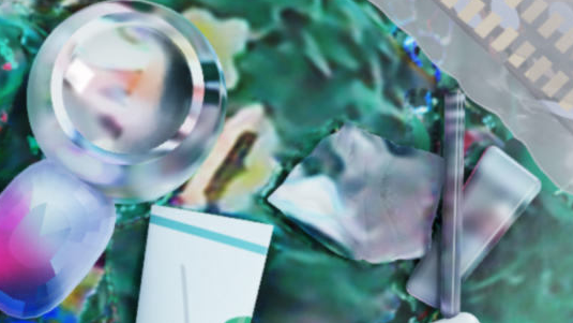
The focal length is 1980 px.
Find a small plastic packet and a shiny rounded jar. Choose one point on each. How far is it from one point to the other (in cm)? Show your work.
Small plastic packet: pixel (375, 194), depth ~ 63.8 cm
Shiny rounded jar: pixel (138, 134), depth ~ 57.8 cm
Gap across the image ~ 7.7 cm
Depth gap = 63.8 - 57.8 = 6.0 cm
Straight-line distance = sqrt(gap across the image**2 + depth gap**2) = sqrt(7.7**2 + 6.0**2) = 9.8 cm
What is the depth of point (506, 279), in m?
0.64
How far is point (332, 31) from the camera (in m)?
0.65
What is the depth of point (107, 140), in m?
0.58
